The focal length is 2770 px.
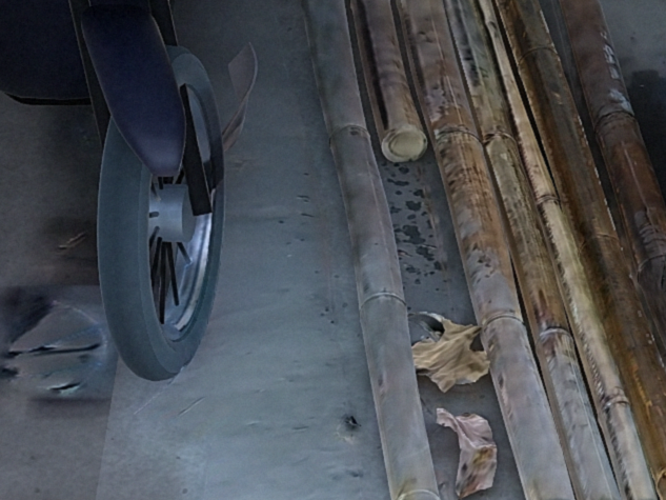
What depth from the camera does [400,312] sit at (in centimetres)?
439.7

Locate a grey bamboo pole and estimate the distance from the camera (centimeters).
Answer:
[330,68], 493.2 centimeters

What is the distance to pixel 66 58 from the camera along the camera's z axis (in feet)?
14.83

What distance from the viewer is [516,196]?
4.63 meters

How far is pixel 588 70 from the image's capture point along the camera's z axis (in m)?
4.92

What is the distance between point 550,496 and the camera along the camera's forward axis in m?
4.04

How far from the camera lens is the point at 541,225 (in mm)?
4587

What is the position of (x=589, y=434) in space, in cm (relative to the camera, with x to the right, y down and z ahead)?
(38.6, 27.7, 416.1)

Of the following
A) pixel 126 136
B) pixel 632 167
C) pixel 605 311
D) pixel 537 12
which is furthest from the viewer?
pixel 537 12

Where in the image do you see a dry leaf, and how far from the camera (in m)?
(470, 365), 4.321 m

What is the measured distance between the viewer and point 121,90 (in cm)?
404.5

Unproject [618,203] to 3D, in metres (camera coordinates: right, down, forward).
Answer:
(0.479, -0.078, 4.646)

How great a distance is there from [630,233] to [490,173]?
0.960 ft

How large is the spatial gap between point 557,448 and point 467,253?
1.632ft

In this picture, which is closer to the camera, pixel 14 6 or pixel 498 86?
pixel 14 6

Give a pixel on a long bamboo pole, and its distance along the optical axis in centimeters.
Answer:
(459, 151), 471.1 centimeters

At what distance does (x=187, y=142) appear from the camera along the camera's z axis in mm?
4252

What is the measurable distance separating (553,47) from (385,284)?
73.4 centimetres

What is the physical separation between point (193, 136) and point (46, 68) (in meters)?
0.42

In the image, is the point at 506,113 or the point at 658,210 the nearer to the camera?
the point at 658,210
